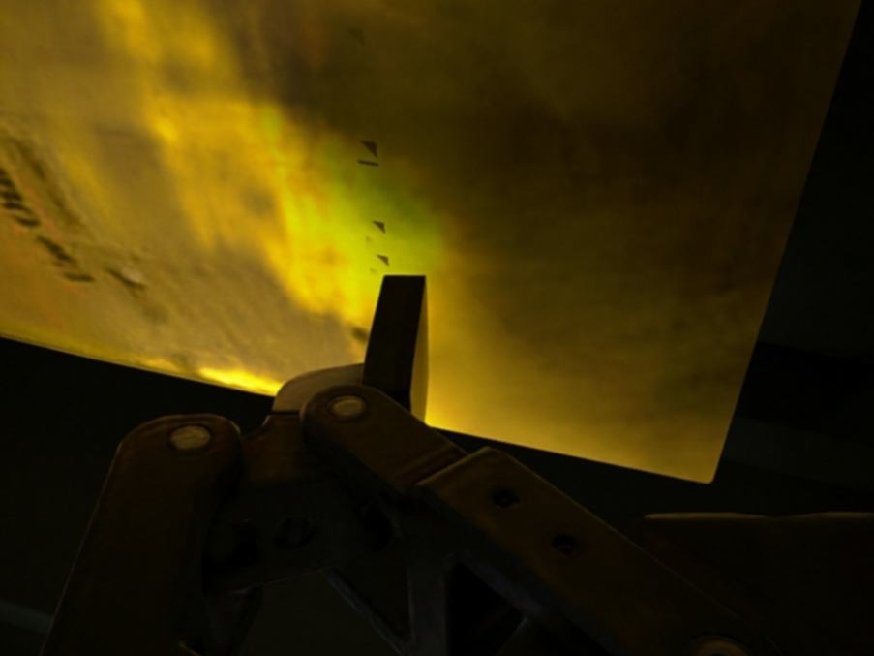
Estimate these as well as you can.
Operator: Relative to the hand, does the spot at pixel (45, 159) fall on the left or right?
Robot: Left, judging by the image.
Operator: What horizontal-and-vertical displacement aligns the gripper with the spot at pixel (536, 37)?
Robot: Go 22 millimeters to the left and 45 millimeters up.
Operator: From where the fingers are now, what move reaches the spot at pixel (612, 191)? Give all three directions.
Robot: Move the gripper 6 millimeters to the left, 15 millimeters up and 16 millimeters forward.
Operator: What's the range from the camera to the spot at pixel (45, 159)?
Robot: 218 millimeters, roughly.
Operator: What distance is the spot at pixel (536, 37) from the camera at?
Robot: Around 157 millimeters.
